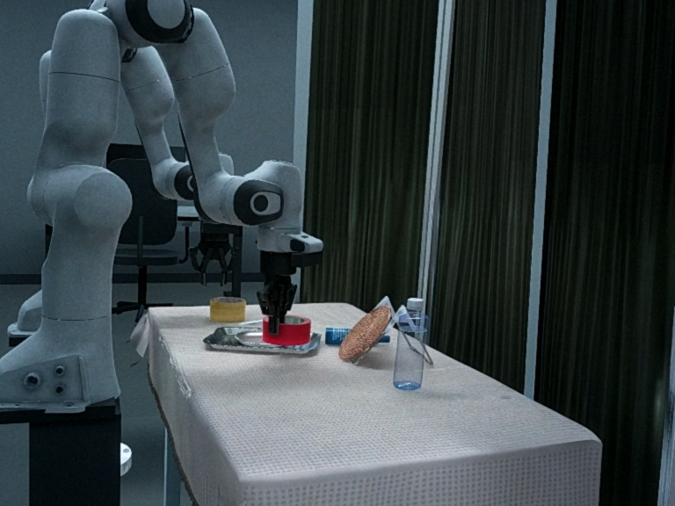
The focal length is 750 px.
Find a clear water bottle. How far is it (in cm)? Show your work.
Pixel: (405, 370)
Opposite edges: (406, 390), (414, 311)
Span in pixels = √((414 - 406)² + (390 - 311)²) = 79 px
True span ≈ 15.1 cm
Depth = focal length · true span / span in pixels = 750 · 15.1 / 79 = 143.4 cm
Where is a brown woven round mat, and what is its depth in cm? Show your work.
Pixel: (362, 337)
Opposite edges: (340, 357), (390, 308)
Span in pixels = √((390 - 340)² + (357 - 308)²) = 70 px
True span ≈ 15.5 cm
Depth = focal length · true span / span in pixels = 750 · 15.5 / 70 = 166.1 cm
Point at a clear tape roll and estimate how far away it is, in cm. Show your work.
Pixel: (218, 314)
Opposite edges: (210, 310), (245, 310)
Span in pixels = 245 - 210 = 35 px
True span ≈ 9.0 cm
Depth = focal length · true span / span in pixels = 750 · 9.0 / 35 = 192.9 cm
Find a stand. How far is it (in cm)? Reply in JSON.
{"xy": [402, 311], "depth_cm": 159.0}
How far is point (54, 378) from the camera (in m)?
1.20
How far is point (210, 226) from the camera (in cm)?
187.6
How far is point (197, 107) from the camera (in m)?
1.34
